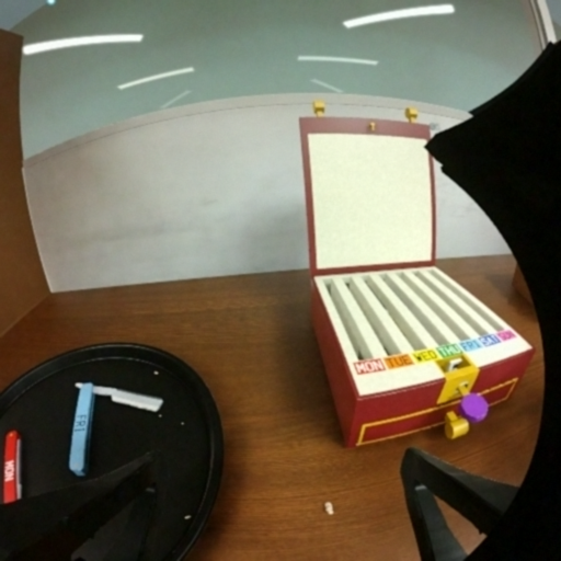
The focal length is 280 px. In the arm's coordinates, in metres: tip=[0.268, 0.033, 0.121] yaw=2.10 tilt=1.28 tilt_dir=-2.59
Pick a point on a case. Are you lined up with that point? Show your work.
Case: pixel (371, 384)
Spot straight below the gripper: (294, 539)
Gap right in the image ~ 0.067 m
Gap up in the image ~ 0.099 m
Image right, in the arm's axes = (cos(yaw), sin(yaw)) = (cos(2.10), sin(2.10)) = (-0.505, 0.863)
Image up, in the arm's axes = (-sin(yaw), cos(yaw)) = (-0.863, -0.505)
Move = gap right * image right + gap up * image up = 0.067 * (-0.505, 0.863) + 0.099 * (-0.863, -0.505) = (-0.119, 0.008) m
Goal = tip + move = (0.268, 0.033) + (-0.119, 0.008) = (0.149, 0.041) m
Distance to move = sqrt((-0.119)**2 + 0.008**2) = 0.119 m
Lined up (within 0.02 m)? 0.119 >= 0.02, so no
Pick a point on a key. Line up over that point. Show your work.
Key: pixel (472, 405)
Spot straight below the gripper: (294, 539)
Gap right in the image ~ 0.154 m
Gap up in the image ~ 0.066 m
Image right, in the arm's axes = (cos(yaw), sin(yaw)) = (cos(2.10), sin(2.10)) = (-0.505, 0.863)
Image up, in the arm's axes = (-sin(yaw), cos(yaw)) = (-0.863, -0.505)
Move = gap right * image right + gap up * image up = 0.154 * (-0.505, 0.863) + 0.066 * (-0.863, -0.505) = (-0.135, 0.100) m
Goal = tip + move = (0.268, 0.033) + (-0.135, 0.100) = (0.133, 0.133) m
Distance to move = sqrt((-0.135)**2 + 0.100**2) = 0.168 m
Lined up to begin with (within 0.02 m)? 0.168 >= 0.02, so no
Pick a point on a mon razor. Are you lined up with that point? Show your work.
Mon razor: pixel (14, 436)
Spot straight below the gripper: (294, 539)
Gap right in the image ~ -0.328 m
Gap up in the image ~ 0.037 m
Image right, in the arm's axes = (cos(yaw), sin(yaw)) = (cos(2.10), sin(2.10)) = (-0.505, 0.863)
Image up, in the arm's axes = (-sin(yaw), cos(yaw)) = (-0.863, -0.505)
Move = gap right * image right + gap up * image up = -0.328 * (-0.505, 0.863) + 0.037 * (-0.863, -0.505) = (0.134, -0.302) m
Goal = tip + move = (0.268, 0.033) + (0.134, -0.302) = (0.402, -0.269) m
Distance to move = sqrt(0.134**2 + (-0.302)**2) = 0.330 m
Lined up (within 0.02 m)? 0.330 >= 0.02, so no
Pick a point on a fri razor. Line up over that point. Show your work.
Fri razor: pixel (80, 457)
Spot straight below the gripper: (294, 539)
Gap right in the image ~ -0.210 m
Gap up in the image ~ 0.044 m
Image right, in the arm's axes = (cos(yaw), sin(yaw)) = (cos(2.10), sin(2.10)) = (-0.505, 0.863)
Image up, in the arm's axes = (-sin(yaw), cos(yaw)) = (-0.863, -0.505)
Move = gap right * image right + gap up * image up = -0.210 * (-0.505, 0.863) + 0.044 * (-0.863, -0.505) = (0.068, -0.203) m
Goal = tip + move = (0.268, 0.033) + (0.068, -0.203) = (0.336, -0.170) m
Distance to move = sqrt(0.068**2 + (-0.203)**2) = 0.214 m
Lined up to begin with (within 0.02 m)? 0.214 >= 0.02, so no
